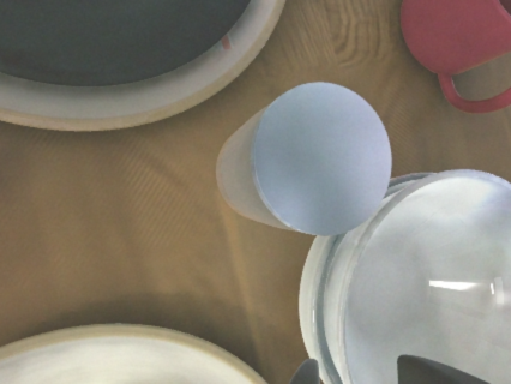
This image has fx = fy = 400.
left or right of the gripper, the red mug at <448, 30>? right
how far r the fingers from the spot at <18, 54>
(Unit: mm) 214
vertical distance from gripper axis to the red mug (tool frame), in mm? 174 up
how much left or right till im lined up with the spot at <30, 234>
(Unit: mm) 165 to the left
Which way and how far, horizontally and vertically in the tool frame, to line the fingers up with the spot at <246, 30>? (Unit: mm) 45 to the left and 164 up
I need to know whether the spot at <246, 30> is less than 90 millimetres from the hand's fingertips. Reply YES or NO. NO.
